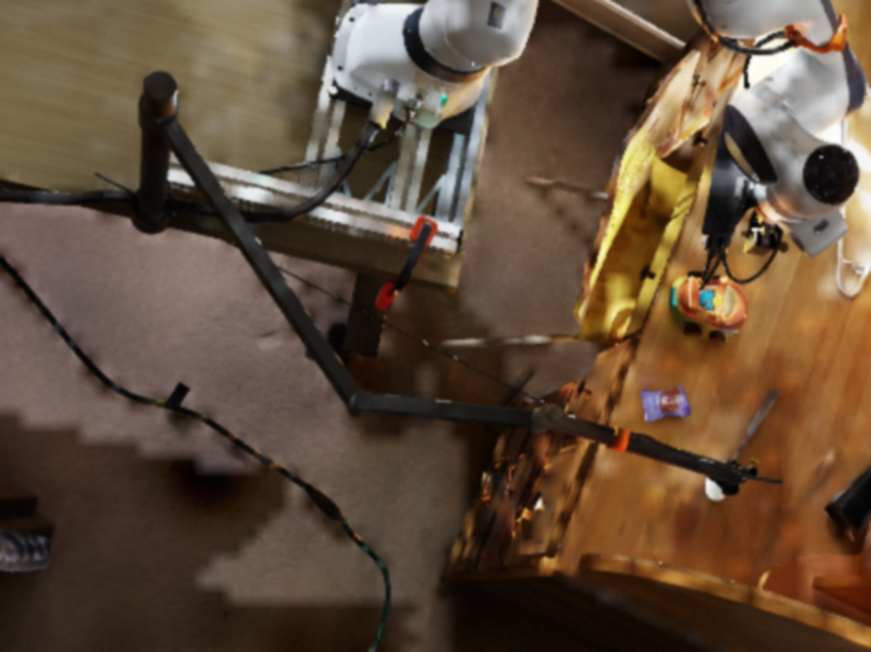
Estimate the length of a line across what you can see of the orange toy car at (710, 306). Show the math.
True size ≈ 12.0 cm
Edges: (669, 300), (747, 313)
Size in pixels = √((747 − 669)² + (313 − 300)²) = 79 px
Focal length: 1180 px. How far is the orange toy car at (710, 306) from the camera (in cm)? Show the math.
Depth = focal length × true size / size in pixels = 1180 × 12.0 / 79 = 179.2 cm
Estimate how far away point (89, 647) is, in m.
2.05
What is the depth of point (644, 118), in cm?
182.2
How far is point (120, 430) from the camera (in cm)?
216.3
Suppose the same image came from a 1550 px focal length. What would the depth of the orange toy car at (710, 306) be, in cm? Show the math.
Depth = focal length × true size / size in pixels = 1550 × 12.0 / 79 = 235.4 cm
